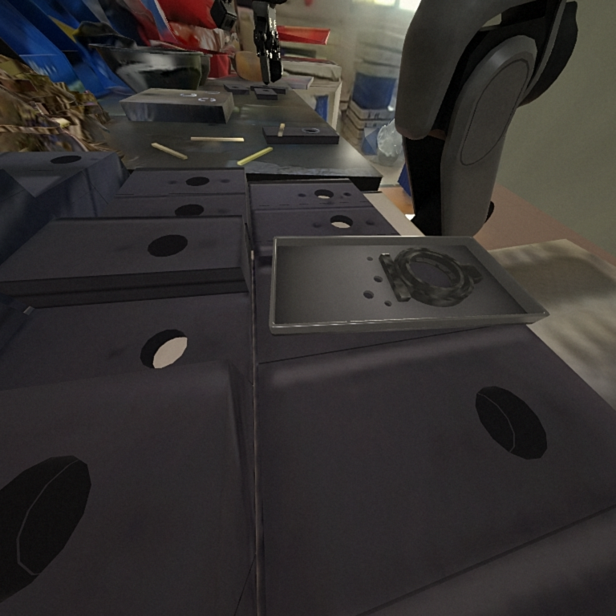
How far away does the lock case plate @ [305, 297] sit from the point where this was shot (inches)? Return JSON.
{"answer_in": 3.0}
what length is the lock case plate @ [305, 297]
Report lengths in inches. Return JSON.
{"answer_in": 4.4}
